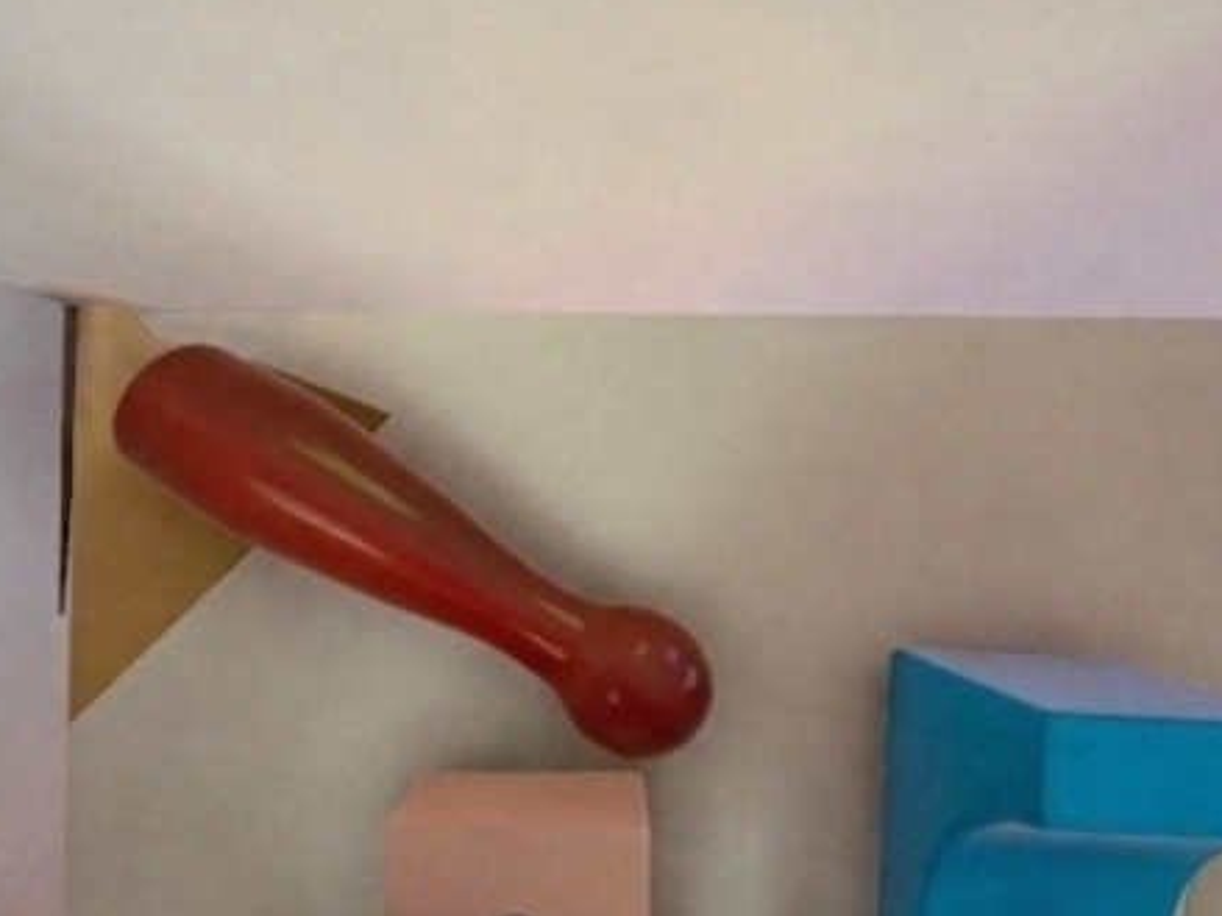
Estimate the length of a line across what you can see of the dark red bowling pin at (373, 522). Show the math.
True span ≈ 7.0 cm
Opposite edges: (130, 382), (706, 715)
Span in the image = √((706 - 130)² + (715 - 382)²) = 665 px
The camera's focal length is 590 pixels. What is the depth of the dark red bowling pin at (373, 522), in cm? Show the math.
Distance = focal length · true span / span in the image = 590 · 7.0 / 665 = 6.2 cm
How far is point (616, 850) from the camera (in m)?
0.065
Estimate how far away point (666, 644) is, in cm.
6.5
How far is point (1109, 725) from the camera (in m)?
0.050
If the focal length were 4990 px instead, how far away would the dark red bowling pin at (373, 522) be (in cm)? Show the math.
Distance = focal length · true span / span in the image = 4990 · 7.0 / 665 = 52.5 cm
